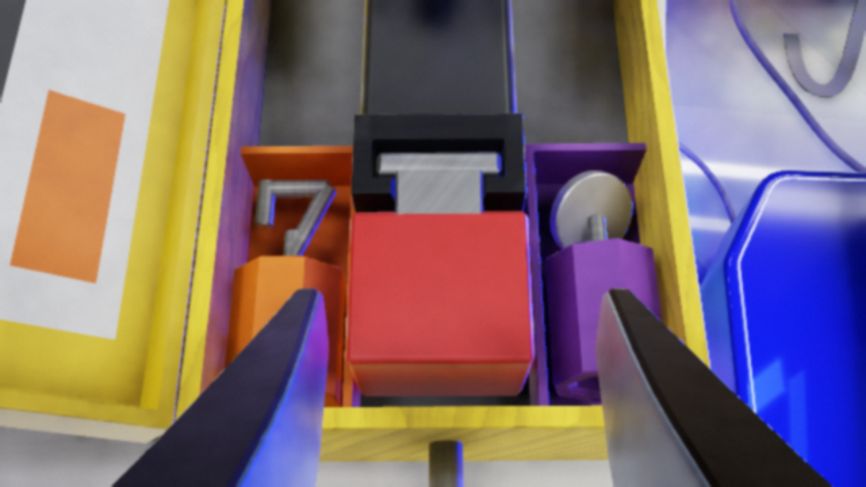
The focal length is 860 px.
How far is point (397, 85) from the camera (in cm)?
13.7
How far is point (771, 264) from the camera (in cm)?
79.9
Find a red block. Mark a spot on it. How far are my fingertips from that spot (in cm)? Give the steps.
Where the fingertips would meet: pixel (464, 344), depth ≈ 10.4 cm
Red block: pixel (459, 336), depth ≈ 11.9 cm
Forward = object depth - fingertip depth = 11.9 - 10.4 = 1.5 cm
Right of the fingertips ≈ 0.0 cm
Down from the fingertips ≈ 0.0 cm
Distance = √(forward² + right² + down²) = √(1.5² + 0.0² + 0.0²) = 1.5 cm
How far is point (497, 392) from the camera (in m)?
0.135
